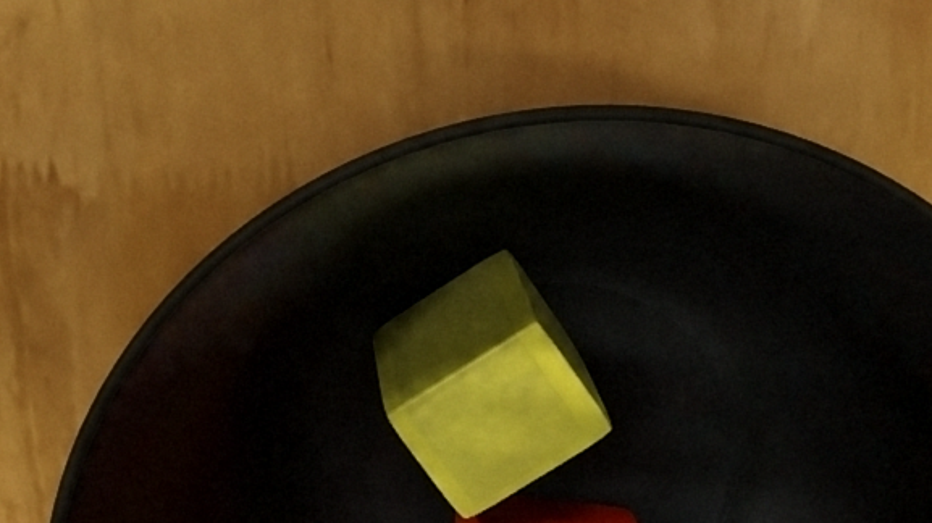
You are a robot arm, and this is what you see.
The width across the yellow block @ <477, 359> works out to four centimetres.
In camera coordinates, the yellow block @ <477, 359> has a depth of eighteen centimetres.
